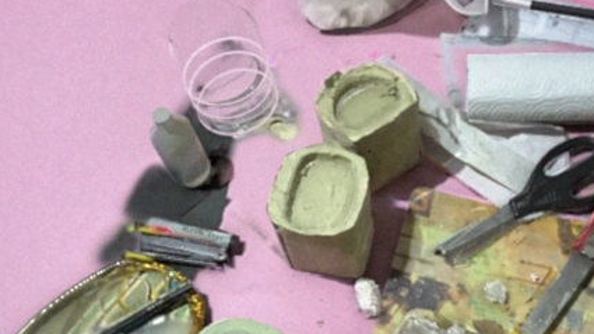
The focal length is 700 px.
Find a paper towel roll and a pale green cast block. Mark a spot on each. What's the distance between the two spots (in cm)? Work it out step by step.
Paper towel roll: at (568, 97), depth ≈ 65.2 cm
Pale green cast block: at (302, 211), depth ≈ 60.0 cm
Offset across the image ≈ 26.9 cm
Depth offset = 65.2 - 60.0 = 5.2 cm
Total distance = √(offset across the image² + depth offset²) = √(26.9² + 5.2²) = 27.4 cm
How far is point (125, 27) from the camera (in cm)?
85.4
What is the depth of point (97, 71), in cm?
82.4
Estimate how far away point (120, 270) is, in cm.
67.8
